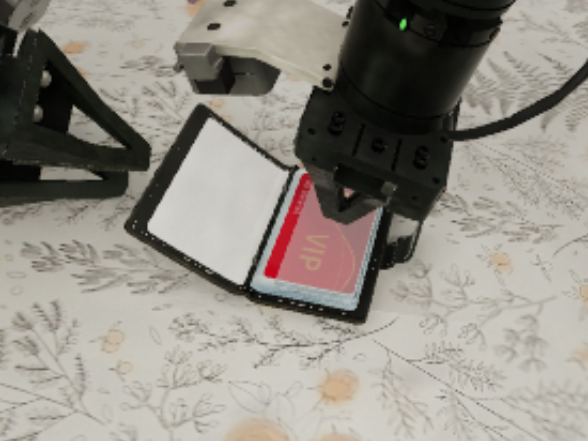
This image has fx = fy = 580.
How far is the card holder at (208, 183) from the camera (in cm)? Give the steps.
Physical size ≈ 14.2 cm
Edges: (158, 167), (375, 283)
Size in the image = √((375 − 158)² + (283 − 167)²) = 246 px
Depth = focal length × physical size / size in the image = 580 × 14.2 / 246 = 33.5 cm
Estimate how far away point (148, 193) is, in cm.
31.7
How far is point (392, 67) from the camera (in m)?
0.22
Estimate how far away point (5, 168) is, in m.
0.30
